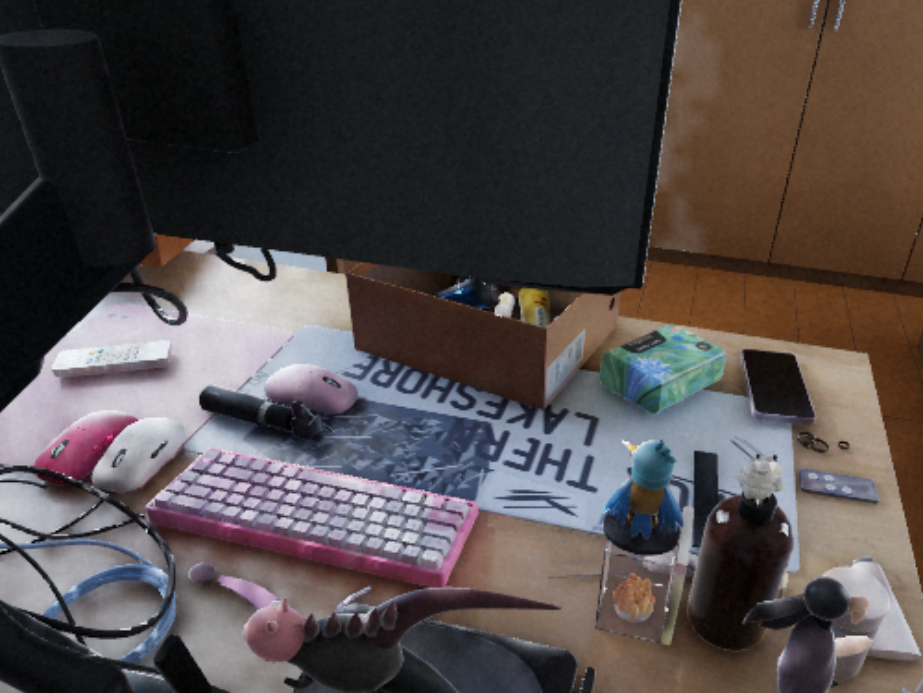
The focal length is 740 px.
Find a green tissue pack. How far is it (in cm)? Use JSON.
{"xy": [647, 366], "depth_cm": 93.3}
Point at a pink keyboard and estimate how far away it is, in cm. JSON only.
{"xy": [381, 533], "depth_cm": 72.6}
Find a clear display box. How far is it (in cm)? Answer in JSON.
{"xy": [654, 584], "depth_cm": 62.5}
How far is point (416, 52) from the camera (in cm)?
41.6
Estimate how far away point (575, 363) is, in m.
0.995
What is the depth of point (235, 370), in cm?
98.1
